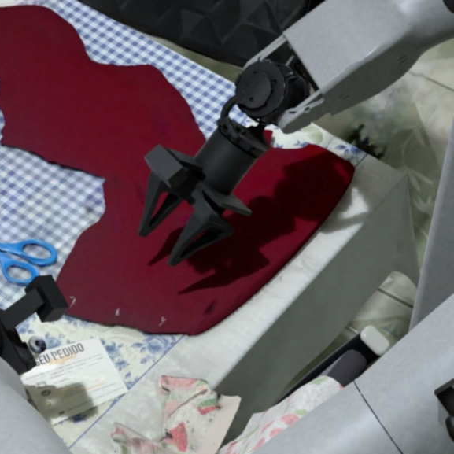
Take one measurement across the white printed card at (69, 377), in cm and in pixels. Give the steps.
Real span ≈ 10.2 cm
Endpoints: (30, 395), (110, 360)
Span in pixels = sqrt((110 - 30)^2 + (395 - 360)^2) = 87 px
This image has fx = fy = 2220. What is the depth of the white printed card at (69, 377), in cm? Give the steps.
Distance = focal length * real span / span in pixels = 2220 * 10.2 / 87 = 260.3 cm
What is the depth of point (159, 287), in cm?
254.0
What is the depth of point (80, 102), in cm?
272.8
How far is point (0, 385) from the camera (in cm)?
205.0
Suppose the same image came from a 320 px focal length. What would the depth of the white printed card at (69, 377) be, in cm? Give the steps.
Distance = focal length * real span / span in pixels = 320 * 10.2 / 87 = 37.5 cm
